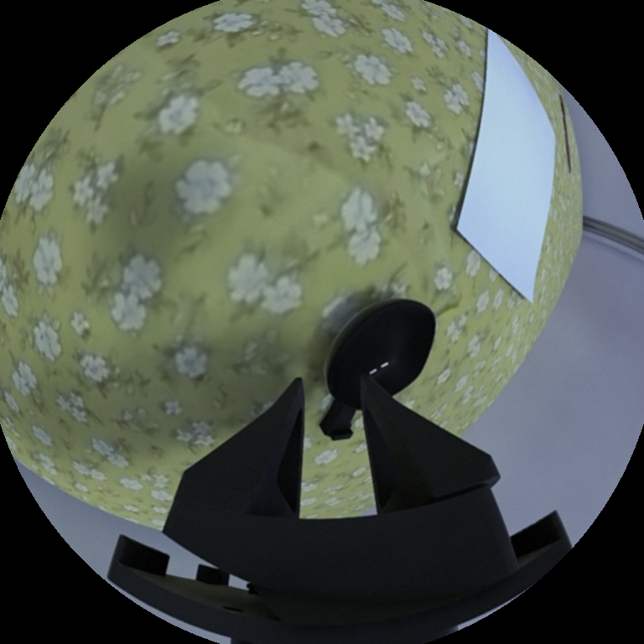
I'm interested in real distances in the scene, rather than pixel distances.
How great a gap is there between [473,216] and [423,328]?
9.0 centimetres

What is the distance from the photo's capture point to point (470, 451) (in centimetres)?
4.1

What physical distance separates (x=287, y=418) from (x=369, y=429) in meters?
0.042

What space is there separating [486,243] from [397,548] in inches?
7.78

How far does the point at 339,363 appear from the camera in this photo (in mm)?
130

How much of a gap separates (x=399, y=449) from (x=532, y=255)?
0.297 m

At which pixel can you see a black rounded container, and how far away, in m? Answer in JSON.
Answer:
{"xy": [372, 348], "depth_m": 0.138}

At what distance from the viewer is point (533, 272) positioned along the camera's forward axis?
204mm

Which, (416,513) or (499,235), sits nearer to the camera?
(416,513)

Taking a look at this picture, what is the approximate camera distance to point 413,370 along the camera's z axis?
144 millimetres

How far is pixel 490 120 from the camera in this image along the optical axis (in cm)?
9.9

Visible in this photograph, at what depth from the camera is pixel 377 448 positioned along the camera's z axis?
87mm

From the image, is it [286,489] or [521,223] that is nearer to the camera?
[286,489]

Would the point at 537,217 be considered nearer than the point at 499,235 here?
No

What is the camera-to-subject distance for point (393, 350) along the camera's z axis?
145 millimetres

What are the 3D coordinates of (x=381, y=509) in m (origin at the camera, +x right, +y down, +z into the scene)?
(0.023, 0.074, 0.069)

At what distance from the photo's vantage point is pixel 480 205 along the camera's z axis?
12.7 cm

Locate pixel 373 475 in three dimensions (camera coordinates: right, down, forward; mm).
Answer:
(22, 66, 83)
